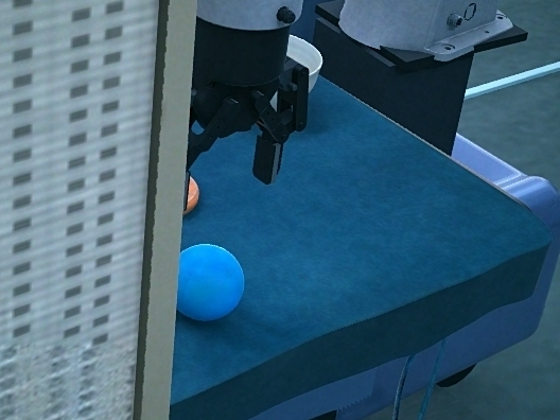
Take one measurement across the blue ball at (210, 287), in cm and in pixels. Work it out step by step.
True size ≈ 6.3 cm
Opposite edges: (208, 321), (213, 245)
Size in the image = √((213 − 208)² + (321 − 245)²) = 76 px
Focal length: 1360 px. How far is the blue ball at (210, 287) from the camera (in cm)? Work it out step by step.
Depth = focal length × true size ÷ size in the image = 1360 × 6.3 ÷ 76 = 112.7 cm
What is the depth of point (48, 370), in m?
0.877
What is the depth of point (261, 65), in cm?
100.2
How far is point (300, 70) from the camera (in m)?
1.071
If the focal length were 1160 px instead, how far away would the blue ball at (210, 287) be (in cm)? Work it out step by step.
Depth = focal length × true size ÷ size in the image = 1160 × 6.3 ÷ 76 = 96.2 cm
